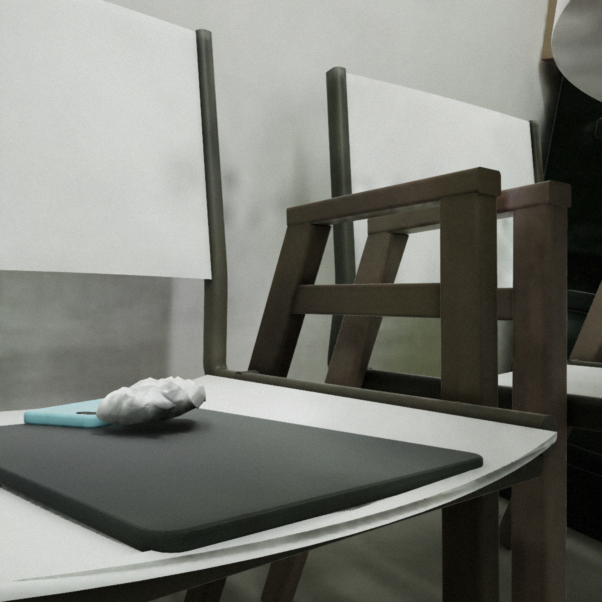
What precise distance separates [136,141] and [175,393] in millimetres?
392

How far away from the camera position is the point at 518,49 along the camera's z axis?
1375 mm

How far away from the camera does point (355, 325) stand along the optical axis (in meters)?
0.823

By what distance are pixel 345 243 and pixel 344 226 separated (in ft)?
0.075

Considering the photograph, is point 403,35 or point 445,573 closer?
point 445,573

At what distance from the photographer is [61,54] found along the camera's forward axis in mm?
706

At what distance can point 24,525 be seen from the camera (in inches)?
11.46

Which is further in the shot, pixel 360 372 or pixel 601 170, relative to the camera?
pixel 601 170

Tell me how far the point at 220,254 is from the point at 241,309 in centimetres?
24.5

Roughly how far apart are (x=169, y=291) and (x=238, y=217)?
15.3 cm

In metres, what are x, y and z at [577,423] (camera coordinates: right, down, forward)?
(0.251, 0.111, 0.618)

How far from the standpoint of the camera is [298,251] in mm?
732

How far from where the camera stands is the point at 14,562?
0.240 meters

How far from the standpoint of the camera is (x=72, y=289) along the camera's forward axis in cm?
86.1

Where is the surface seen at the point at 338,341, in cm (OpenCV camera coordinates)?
(4.7, 5.1, 85.0)

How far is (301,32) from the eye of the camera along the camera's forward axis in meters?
1.022

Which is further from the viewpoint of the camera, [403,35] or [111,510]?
[403,35]
